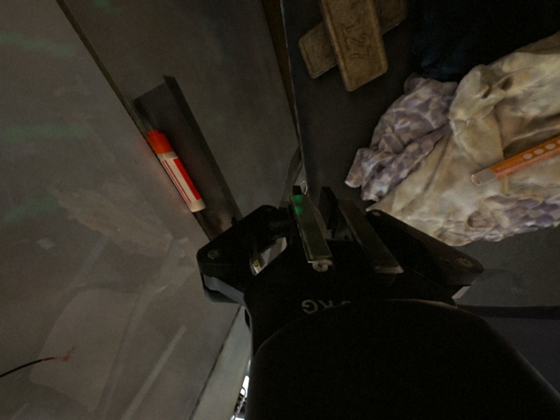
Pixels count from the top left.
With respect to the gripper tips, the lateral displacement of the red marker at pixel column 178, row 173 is one hundred seventy-seven millimetres left.
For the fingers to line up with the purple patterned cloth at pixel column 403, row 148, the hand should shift one hundred seventy-three millimetres right.
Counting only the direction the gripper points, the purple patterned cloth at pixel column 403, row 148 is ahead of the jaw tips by one hundred fifty-four millimetres.
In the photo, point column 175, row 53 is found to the left of the gripper.
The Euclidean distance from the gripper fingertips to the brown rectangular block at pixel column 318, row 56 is two hundred twenty-one millimetres.
